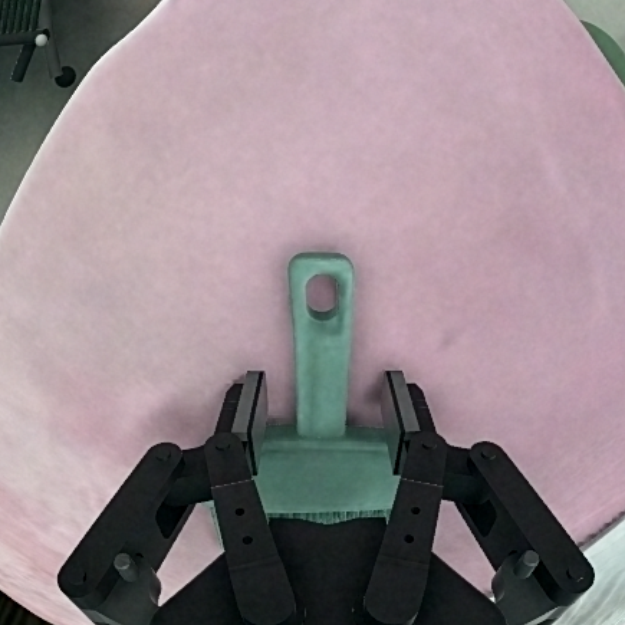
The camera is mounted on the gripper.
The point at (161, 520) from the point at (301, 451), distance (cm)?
6.9 cm
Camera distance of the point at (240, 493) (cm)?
10.4 cm
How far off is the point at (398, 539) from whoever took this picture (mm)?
90 mm
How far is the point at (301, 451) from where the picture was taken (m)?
0.173 m
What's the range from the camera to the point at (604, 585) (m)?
0.296 m
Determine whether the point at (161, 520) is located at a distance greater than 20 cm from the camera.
no
